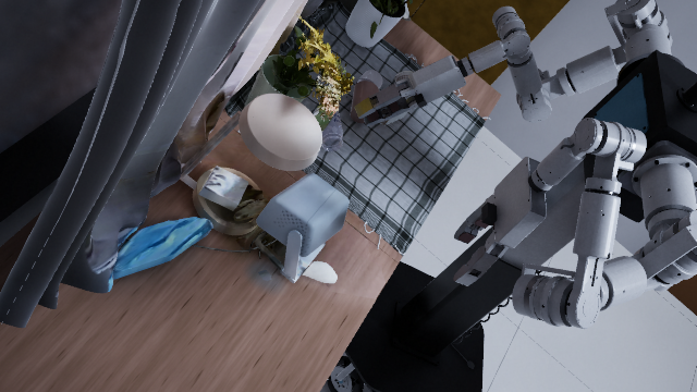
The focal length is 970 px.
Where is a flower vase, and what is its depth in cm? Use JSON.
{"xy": [286, 77], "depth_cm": 253.1}
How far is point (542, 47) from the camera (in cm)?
409.1
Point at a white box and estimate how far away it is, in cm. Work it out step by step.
Location: (220, 180)
Edge pixels: (206, 179), (241, 196)
Apparent size = √((241 − 206)² + (196 − 179)²) = 39 px
Actual size ≈ 9.2 cm
Depth = focal length × actual size / apparent size = 970 × 9.2 / 39 = 228.8 cm
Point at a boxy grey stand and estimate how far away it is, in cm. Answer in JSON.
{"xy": [321, 217], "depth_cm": 223.6}
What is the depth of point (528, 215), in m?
1.891
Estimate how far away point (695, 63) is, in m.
3.843
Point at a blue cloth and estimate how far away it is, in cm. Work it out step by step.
Location: (142, 248)
Edge pixels: (153, 224), (166, 262)
Apparent size = √((166 − 153)² + (262 − 224)²) = 40 px
Actual size ≈ 9.0 cm
Depth = focal length × actual size / apparent size = 970 × 9.0 / 40 = 218.2 cm
